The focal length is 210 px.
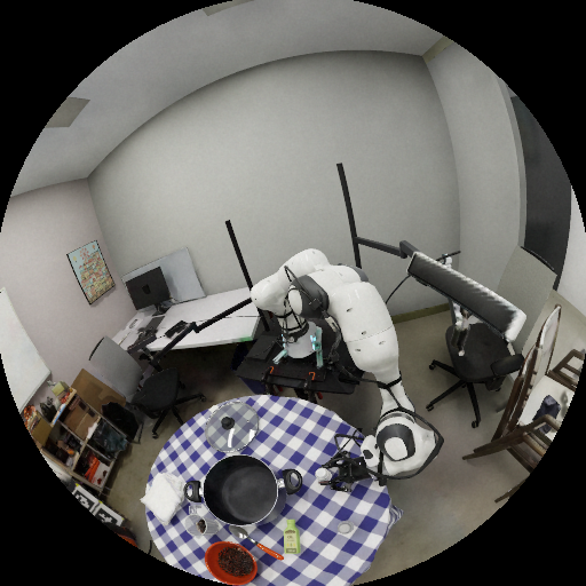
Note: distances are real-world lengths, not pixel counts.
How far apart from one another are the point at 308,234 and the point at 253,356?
3.610 ft

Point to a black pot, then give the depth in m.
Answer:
[240,480], 0.479 m

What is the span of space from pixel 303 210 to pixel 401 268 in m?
1.033

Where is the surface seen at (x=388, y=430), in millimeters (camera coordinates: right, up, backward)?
(206, -297, -341)

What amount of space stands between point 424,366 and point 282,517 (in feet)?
5.191

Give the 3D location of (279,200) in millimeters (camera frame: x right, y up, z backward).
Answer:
(-105, 738, -1537)

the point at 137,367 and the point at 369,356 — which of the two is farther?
the point at 137,367

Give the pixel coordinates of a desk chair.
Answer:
(128, 372)

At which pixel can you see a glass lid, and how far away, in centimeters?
(240, 420), 69.0 centimeters

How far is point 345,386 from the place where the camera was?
75.4cm

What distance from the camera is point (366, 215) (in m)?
1.539

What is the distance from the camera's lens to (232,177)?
1.456m

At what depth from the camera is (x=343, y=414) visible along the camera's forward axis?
4.303 feet

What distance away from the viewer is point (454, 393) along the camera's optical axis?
110.2 centimetres

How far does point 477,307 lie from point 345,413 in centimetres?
147.2

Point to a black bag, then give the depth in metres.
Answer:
[111, 414], 1.113 metres

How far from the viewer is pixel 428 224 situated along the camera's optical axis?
150.6cm

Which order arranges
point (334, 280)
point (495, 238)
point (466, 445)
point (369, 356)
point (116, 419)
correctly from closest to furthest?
point (369, 356)
point (334, 280)
point (466, 445)
point (495, 238)
point (116, 419)

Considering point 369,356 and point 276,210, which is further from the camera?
point 276,210

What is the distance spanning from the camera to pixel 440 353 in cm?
147.9

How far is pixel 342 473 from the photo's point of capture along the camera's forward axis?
1.332ft

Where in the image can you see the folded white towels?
(163, 481)
